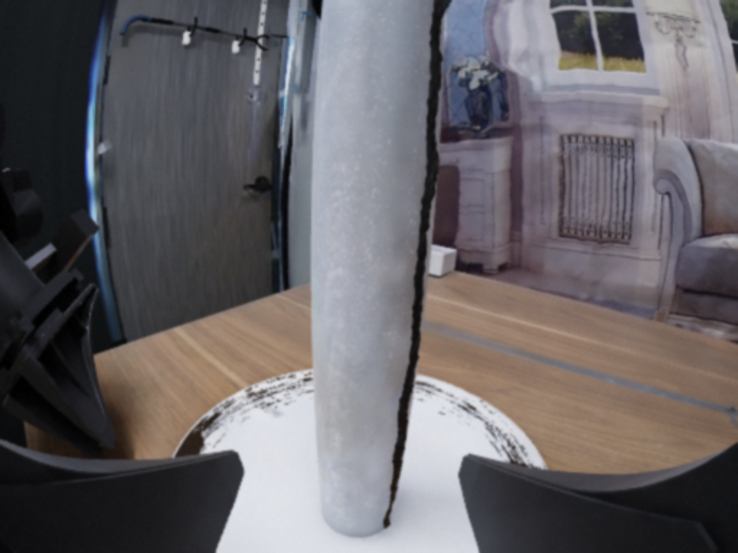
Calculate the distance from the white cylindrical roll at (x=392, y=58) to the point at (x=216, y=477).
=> Around 134 mm, point to point.
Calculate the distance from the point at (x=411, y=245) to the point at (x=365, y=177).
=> Around 27 mm, point to point.
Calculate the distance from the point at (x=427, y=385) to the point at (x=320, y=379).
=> Around 195 mm, point to point.
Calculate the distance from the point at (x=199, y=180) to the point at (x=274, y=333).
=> Around 1358 mm, point to point.
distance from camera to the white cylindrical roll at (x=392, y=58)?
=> That's 89 mm.
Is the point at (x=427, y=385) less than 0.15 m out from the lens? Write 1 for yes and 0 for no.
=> 0
